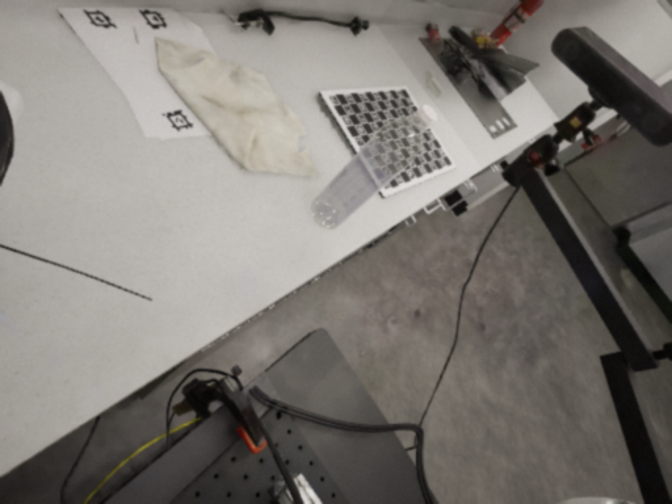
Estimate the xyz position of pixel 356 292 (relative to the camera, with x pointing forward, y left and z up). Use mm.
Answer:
(1879, -102, -200)

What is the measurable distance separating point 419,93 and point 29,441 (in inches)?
49.86

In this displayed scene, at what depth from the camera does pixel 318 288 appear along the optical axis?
176.0 cm

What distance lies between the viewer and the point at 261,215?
66.5cm

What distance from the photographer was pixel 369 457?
1.844 feet

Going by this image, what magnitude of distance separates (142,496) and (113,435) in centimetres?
88.5

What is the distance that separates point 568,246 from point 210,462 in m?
0.510

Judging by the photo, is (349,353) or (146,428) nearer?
(146,428)

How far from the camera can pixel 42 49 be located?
0.575m

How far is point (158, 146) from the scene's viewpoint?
0.611 m

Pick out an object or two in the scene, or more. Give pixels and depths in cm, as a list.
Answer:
- paper (110, 38): 65.2 cm
- water bottle (399, 145): 55.7 cm
- cloth (264, 137): 72.8 cm

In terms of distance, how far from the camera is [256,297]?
0.589m

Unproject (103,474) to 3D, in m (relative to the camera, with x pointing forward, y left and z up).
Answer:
(1.057, 0.654, -0.625)

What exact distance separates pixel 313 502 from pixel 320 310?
1.250 metres

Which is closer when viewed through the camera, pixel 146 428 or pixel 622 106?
pixel 622 106

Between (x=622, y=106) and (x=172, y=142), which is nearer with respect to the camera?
(x=622, y=106)

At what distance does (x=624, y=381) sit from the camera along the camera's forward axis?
1.437ft

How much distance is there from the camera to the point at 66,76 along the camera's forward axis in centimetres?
57.7
